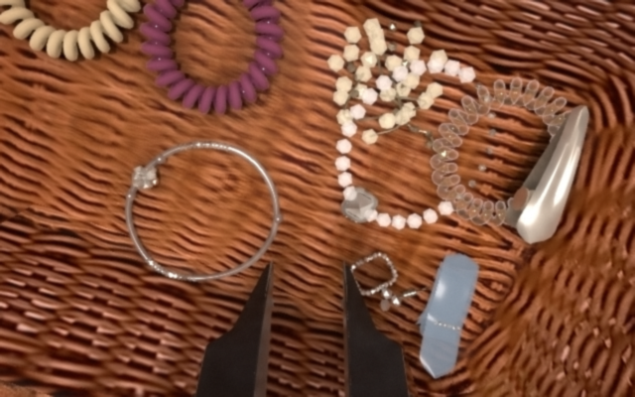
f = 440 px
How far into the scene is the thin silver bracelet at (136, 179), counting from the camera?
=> 16.9 centimetres
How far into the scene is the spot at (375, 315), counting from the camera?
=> 19.1 centimetres
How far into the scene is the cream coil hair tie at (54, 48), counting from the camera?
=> 15.2 centimetres
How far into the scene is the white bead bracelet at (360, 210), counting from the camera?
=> 16.3 centimetres
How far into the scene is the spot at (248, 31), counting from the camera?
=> 15.9 centimetres
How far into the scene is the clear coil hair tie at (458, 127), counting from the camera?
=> 16.0 centimetres
